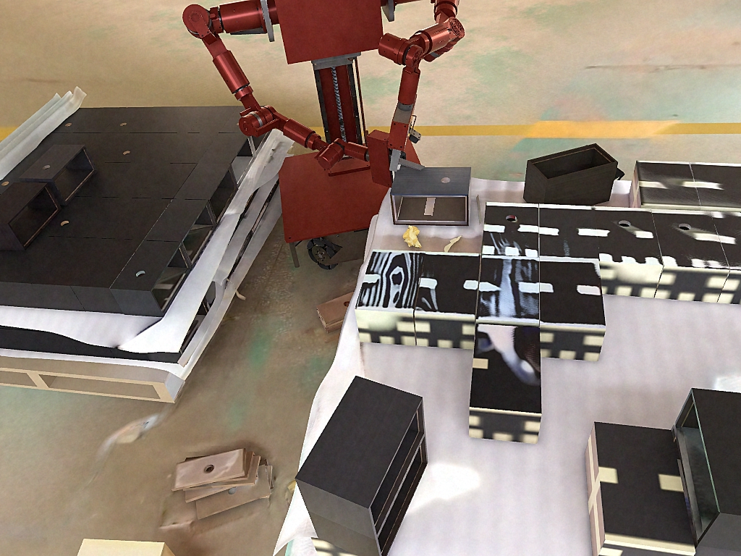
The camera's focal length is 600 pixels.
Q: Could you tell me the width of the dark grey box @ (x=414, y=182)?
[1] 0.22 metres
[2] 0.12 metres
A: [1] 0.22 metres
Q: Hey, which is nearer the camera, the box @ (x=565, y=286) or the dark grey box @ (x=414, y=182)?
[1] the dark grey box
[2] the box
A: [2] the box
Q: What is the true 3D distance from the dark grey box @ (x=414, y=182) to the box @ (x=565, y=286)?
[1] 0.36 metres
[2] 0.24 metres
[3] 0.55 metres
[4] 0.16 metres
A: [3] 0.55 metres
